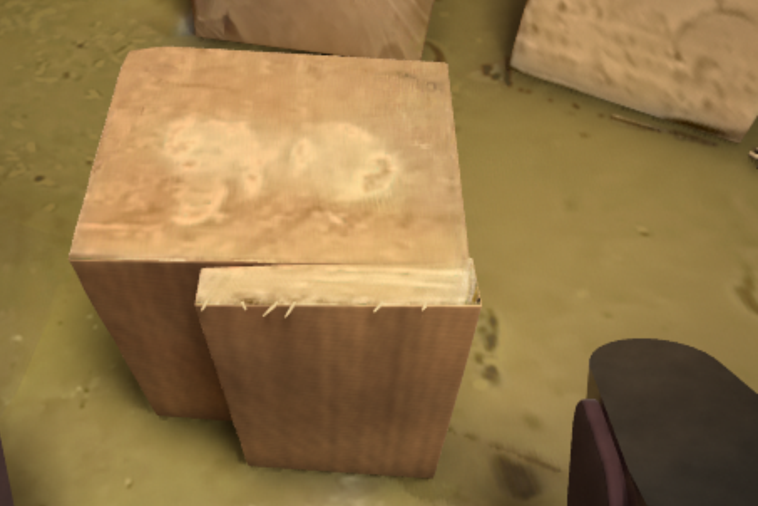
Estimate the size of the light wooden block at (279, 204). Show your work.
Actual span: about 9.8 cm
Opposite edges: (262, 467), (290, 53)
Span in pixels = sqrt((290 - 262)^2 + (467 - 53)^2) = 415 px
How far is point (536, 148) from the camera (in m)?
0.286
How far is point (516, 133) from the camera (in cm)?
28.9
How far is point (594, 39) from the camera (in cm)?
28.0
